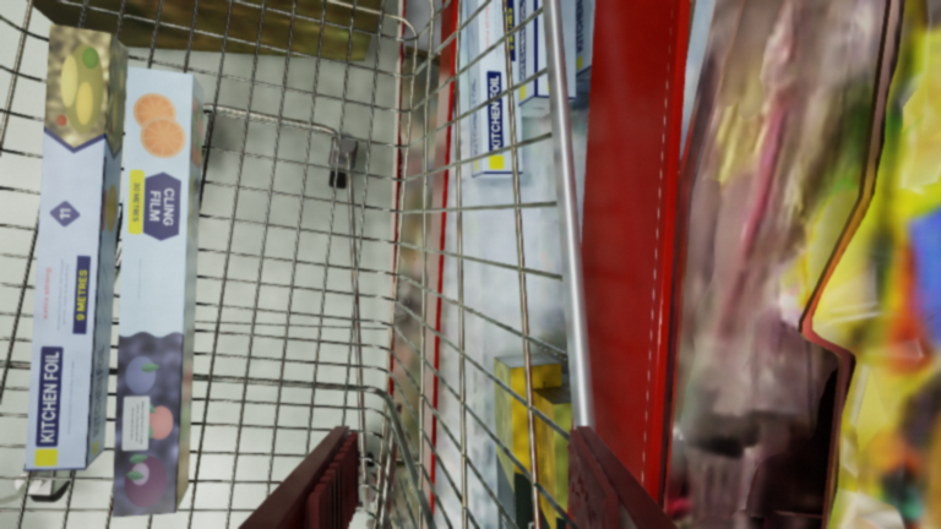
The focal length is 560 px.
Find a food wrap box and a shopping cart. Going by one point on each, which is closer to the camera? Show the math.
Food wrap box: pixel (154, 327), depth ≈ 41.1 cm
Shopping cart: pixel (581, 364), depth ≈ 20.9 cm
Compare the depths: 20.9 < 41.1
Closer: shopping cart
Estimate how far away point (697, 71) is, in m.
0.208
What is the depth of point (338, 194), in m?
0.862
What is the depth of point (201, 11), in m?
0.661
